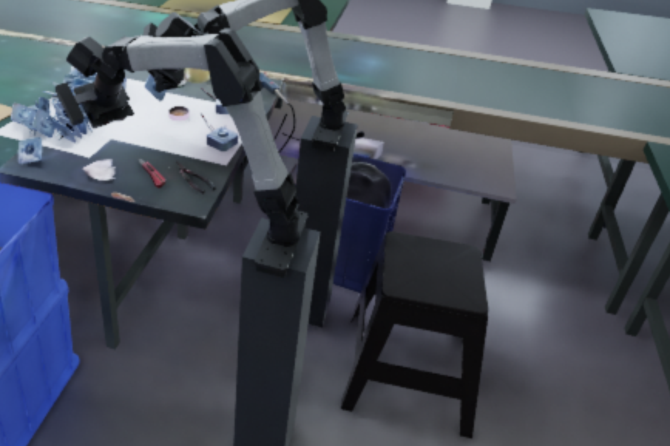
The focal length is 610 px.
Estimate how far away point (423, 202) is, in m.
2.70
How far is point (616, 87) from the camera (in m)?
2.10
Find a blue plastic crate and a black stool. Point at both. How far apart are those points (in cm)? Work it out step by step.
Blue plastic crate: at (14, 400), depth ≈ 158.8 cm
Black stool: at (439, 272), depth ≈ 169.8 cm
Offset across the image ≈ 118.3 cm
Depth offset = 169.8 - 158.8 = 11.0 cm
Straight-line distance = √(offset across the image² + depth offset²) = √(118.3² + 11.0²) = 118.8 cm
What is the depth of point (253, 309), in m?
1.37
